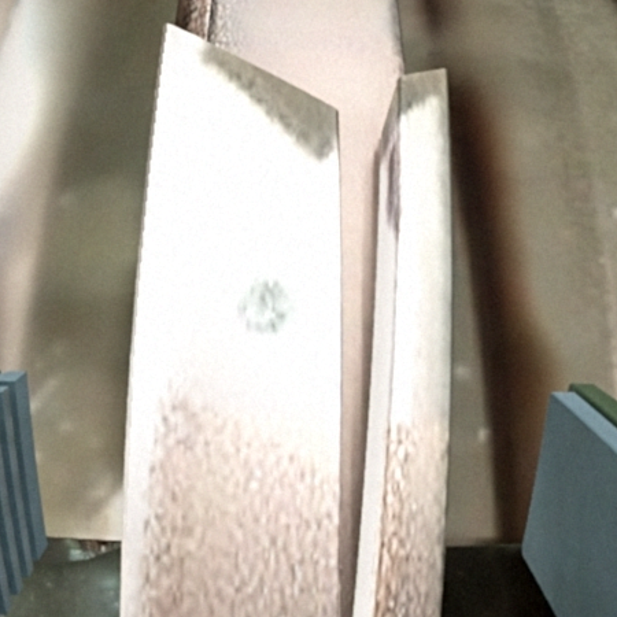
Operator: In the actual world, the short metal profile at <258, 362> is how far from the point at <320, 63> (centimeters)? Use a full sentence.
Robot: Measured in 3D, the distance from the short metal profile at <258, 362> to the point at <320, 63> is 7.8 cm.
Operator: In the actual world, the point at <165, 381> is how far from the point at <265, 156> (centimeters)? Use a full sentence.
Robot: Measured in 3D, the distance from the point at <165, 381> to the point at <265, 156> is 3.8 cm.
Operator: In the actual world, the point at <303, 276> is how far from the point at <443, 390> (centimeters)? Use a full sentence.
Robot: Measured in 3D, the distance from the point at <303, 276> to the point at <443, 390> is 2.6 cm.
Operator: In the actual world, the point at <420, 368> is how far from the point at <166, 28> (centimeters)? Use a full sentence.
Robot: Measured in 3D, the distance from the point at <420, 368> to the point at <166, 28> is 7.1 cm.
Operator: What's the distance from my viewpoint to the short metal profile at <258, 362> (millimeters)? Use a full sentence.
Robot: From the lens, the short metal profile at <258, 362> is about 91 mm away.
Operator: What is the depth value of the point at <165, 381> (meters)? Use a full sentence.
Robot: The point at <165, 381> lies at roughly 0.088 m from the camera.
